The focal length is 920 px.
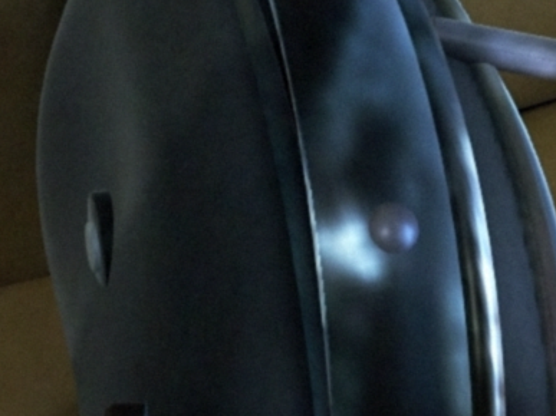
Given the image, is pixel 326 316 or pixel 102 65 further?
pixel 102 65

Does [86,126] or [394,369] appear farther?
[86,126]

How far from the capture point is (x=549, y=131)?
1.418ft

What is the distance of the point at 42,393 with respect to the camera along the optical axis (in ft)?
1.196

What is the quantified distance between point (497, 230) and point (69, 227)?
0.485 ft

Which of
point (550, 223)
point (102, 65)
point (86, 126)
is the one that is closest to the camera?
point (550, 223)

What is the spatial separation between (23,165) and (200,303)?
223 millimetres

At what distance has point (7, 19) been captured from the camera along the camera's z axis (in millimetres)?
313

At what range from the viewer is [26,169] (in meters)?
0.367

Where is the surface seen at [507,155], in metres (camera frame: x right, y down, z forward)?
(0.043, -0.010, 0.175)

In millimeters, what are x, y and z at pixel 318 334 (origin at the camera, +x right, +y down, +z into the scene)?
(7, 21, 153)

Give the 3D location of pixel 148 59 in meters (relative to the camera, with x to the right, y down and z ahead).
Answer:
(-0.026, -0.030, 0.186)

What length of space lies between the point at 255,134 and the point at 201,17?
0.098ft

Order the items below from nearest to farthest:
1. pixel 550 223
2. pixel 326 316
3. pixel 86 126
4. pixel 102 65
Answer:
pixel 326 316 < pixel 550 223 < pixel 102 65 < pixel 86 126

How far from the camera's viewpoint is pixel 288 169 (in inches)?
6.29

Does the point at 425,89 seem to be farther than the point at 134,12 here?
No

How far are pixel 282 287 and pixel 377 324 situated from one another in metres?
0.018

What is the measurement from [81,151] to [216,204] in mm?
107

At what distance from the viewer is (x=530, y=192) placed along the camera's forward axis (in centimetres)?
17.2

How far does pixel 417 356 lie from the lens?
0.152m

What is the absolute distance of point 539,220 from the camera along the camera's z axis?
0.171m

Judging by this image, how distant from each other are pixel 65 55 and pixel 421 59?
137 millimetres

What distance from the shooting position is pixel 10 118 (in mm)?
343
